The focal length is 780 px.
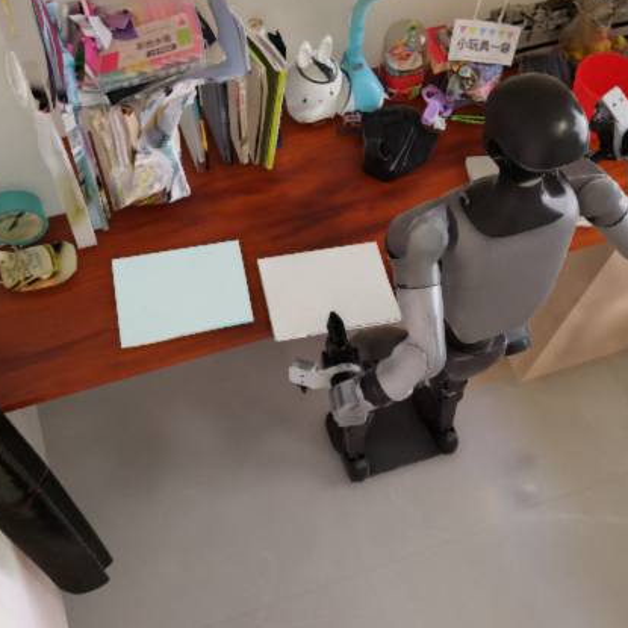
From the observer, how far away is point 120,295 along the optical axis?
1.41m

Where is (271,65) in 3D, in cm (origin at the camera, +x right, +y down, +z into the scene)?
(-7.4, -43.2, 136.4)

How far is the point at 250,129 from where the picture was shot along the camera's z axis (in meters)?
1.52

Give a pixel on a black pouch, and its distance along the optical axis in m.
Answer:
(391, 144), 1.573 m

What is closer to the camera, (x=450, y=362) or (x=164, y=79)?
(x=164, y=79)

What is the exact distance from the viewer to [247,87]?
1458mm

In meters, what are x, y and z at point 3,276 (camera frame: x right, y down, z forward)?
(-0.553, -0.067, 1.378)

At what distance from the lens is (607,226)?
1.24 m

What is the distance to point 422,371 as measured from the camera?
1.16 meters

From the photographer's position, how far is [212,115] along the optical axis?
1.54 meters

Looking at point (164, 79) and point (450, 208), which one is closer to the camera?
point (450, 208)

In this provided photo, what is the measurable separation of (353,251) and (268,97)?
324 millimetres

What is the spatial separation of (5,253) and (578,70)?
1161 mm

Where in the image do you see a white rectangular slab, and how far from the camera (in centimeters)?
[304, 303], 141.6 centimeters

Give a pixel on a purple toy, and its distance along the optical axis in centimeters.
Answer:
(435, 97), 164.8 centimeters

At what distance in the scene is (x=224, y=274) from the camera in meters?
1.44

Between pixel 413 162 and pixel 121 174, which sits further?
pixel 413 162

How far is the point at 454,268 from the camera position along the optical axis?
3.853 feet

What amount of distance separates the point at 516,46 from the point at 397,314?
27.54 inches

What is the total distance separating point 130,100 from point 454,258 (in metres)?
0.61
